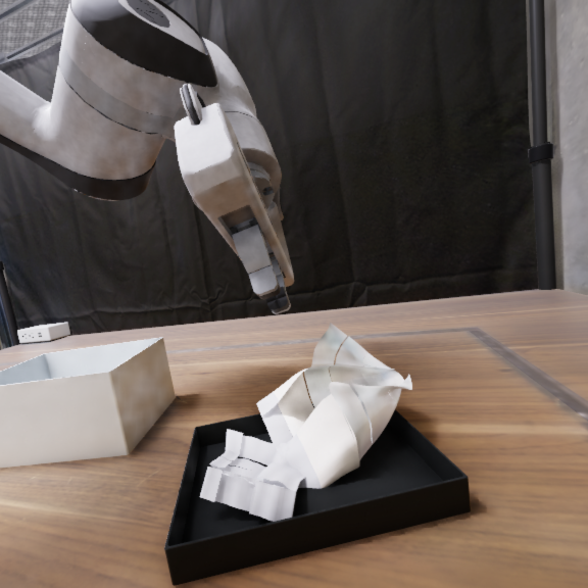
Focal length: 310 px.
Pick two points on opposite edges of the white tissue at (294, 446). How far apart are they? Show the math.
Physical span ≈ 15.8 cm
Endpoints: (235, 507), (378, 360)
Span in pixels = √((378 − 235)² + (507 − 360)²) = 205 px
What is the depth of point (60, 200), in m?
0.946
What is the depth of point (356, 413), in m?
0.206
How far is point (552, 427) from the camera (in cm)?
22.1
